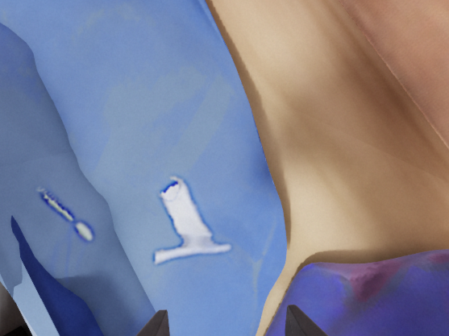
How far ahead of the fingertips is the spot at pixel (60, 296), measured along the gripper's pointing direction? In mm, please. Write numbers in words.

seventy-nine millimetres

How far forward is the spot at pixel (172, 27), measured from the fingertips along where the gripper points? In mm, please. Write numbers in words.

two hundred one millimetres

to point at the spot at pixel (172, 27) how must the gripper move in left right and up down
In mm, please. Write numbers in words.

left: thirty-eight millimetres, then up: one hundred twelve millimetres

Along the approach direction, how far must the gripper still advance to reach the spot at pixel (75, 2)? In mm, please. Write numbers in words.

one hundred eighty-one millimetres

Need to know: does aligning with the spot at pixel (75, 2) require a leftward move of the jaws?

yes

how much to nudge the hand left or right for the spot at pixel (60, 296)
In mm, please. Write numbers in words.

left: one hundred six millimetres

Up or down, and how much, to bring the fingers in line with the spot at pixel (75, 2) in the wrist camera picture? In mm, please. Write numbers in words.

up: one hundred twenty-six millimetres

